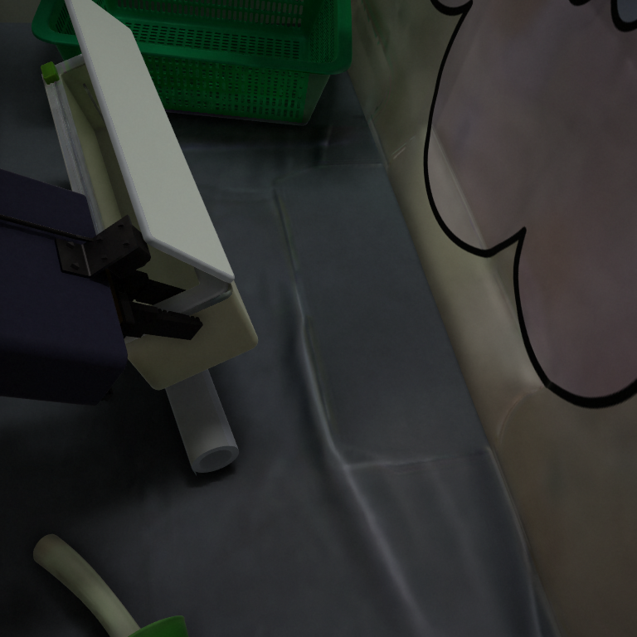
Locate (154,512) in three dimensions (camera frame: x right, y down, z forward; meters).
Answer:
(-0.129, 0.153, 0.582)

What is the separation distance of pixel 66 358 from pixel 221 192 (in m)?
0.46

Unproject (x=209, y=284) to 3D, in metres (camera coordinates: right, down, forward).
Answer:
(-0.075, -0.024, 0.505)

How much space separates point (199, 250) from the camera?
1.579 feet

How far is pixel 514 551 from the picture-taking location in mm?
599

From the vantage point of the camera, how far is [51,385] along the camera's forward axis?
0.40 m

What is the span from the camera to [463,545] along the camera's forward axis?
1.959ft

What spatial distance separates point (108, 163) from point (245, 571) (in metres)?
0.40

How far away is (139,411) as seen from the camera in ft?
2.08

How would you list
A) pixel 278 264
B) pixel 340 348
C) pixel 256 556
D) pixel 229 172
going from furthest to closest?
pixel 229 172, pixel 278 264, pixel 340 348, pixel 256 556

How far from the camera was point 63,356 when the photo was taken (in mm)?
386

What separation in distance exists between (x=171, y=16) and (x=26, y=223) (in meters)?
0.67

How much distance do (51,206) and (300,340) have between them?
0.30m

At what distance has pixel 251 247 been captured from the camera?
76.9cm

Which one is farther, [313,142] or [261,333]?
[313,142]

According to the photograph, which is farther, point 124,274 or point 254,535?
point 254,535

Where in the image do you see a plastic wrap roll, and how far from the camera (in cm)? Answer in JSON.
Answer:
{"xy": [202, 425], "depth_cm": 58.9}

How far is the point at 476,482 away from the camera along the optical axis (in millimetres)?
634
